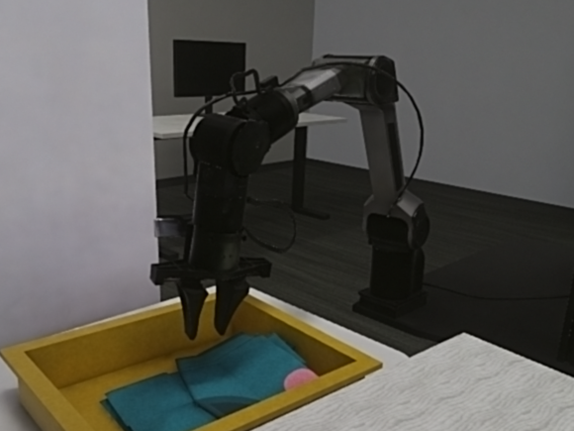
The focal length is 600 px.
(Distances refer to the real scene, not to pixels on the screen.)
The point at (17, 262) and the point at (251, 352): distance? 14.2 inches
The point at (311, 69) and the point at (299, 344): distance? 14.1 inches
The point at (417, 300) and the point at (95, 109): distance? 23.8 inches
